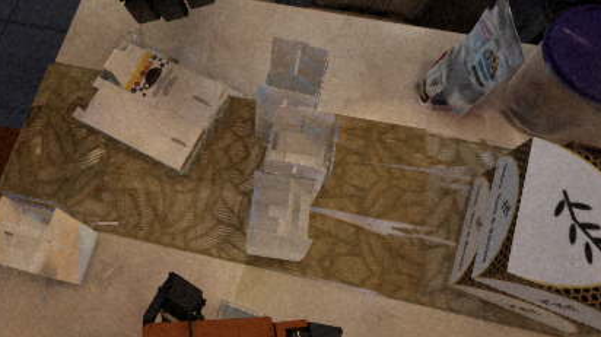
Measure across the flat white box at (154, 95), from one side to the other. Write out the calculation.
Real size ≈ 19.8 cm
Edge pixels: (130, 145), (171, 63)
Apparent size = √((171 − 130)² + (145 − 63)²) = 92 px
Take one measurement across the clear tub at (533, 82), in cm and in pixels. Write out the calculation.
Real size ≈ 15.7 cm
Edge pixels: (518, 70), (579, 129)
Apparent size = √((579 − 518)² + (129 − 70)²) = 85 px
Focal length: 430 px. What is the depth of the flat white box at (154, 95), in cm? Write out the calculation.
Distance = focal length × real size / apparent size = 430 × 19.8 / 92 = 92.5 cm
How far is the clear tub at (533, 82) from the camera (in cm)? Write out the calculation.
Distance = focal length × real size / apparent size = 430 × 15.7 / 85 = 79.4 cm
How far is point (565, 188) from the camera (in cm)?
63.5
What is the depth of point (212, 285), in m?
0.799
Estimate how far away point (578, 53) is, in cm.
74.8
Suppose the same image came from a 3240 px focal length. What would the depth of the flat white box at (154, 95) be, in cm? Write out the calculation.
Distance = focal length × real size / apparent size = 3240 × 19.8 / 92 = 697.3 cm
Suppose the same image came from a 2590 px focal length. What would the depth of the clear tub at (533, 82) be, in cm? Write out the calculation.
Distance = focal length × real size / apparent size = 2590 × 15.7 / 85 = 478.4 cm
